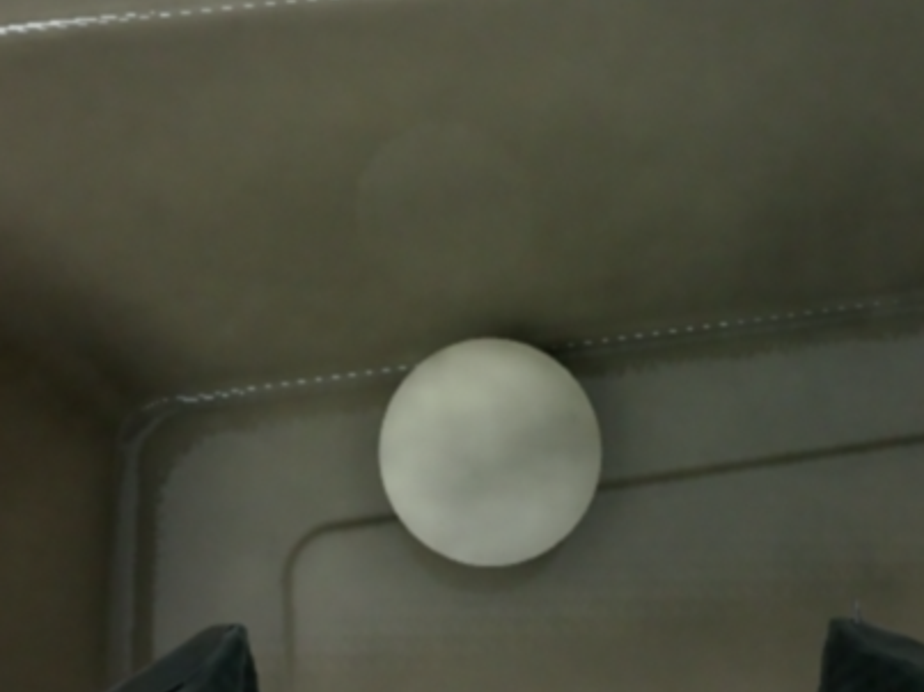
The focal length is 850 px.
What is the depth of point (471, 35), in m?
0.126
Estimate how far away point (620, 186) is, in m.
0.154
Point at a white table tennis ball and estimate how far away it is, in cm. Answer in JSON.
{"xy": [471, 427], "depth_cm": 13.7}
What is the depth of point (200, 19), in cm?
11.7
